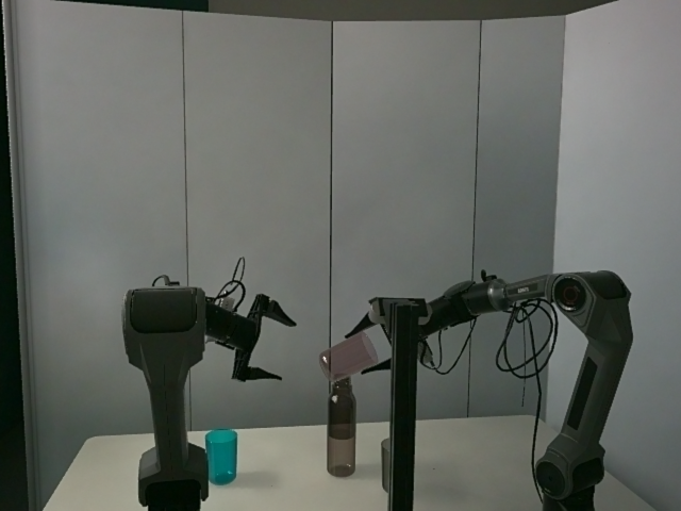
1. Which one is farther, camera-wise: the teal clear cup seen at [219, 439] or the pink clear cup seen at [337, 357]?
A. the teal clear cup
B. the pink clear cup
A.
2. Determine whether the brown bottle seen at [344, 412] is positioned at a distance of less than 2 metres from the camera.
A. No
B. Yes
B.
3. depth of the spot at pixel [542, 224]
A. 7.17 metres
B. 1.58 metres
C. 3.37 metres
B.
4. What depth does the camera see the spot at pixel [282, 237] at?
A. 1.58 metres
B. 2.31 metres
A.
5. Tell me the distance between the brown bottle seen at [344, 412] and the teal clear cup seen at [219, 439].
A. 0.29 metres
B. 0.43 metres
A.
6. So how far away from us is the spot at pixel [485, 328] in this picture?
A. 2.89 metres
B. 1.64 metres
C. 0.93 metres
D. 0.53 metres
B.
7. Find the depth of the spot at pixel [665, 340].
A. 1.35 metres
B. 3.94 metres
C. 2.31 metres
A.
